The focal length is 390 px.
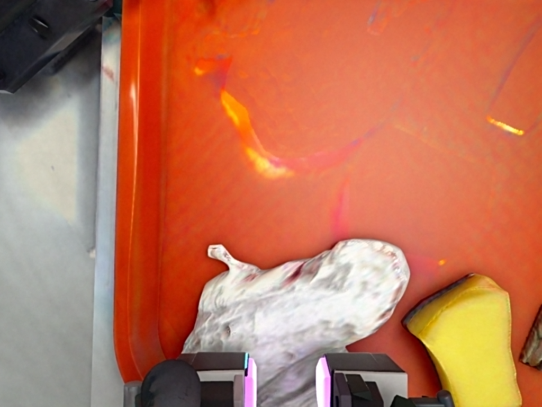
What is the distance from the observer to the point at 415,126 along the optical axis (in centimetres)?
20.5

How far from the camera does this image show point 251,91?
20.5 cm

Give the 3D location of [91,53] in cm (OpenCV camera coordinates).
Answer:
(-9.9, -8.3, 21.7)

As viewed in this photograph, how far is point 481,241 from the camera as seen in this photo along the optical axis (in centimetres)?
20.5

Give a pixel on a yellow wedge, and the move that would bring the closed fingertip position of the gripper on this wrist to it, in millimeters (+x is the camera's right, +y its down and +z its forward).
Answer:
[459, 338], offset (80, -12, 7)

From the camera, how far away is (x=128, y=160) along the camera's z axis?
19.2 centimetres

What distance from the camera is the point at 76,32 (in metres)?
0.18

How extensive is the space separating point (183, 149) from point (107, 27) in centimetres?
8.0

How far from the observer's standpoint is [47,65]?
8.56 inches

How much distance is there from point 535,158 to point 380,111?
0.08 metres

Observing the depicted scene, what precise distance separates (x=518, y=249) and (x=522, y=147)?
53 mm

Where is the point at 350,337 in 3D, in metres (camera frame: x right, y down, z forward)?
(0.039, 0.066, 0.192)

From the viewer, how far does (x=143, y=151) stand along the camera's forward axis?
7.68 inches

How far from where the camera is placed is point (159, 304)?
0.20m

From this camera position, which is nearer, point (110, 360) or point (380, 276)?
point (380, 276)

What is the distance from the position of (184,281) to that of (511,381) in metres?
0.16
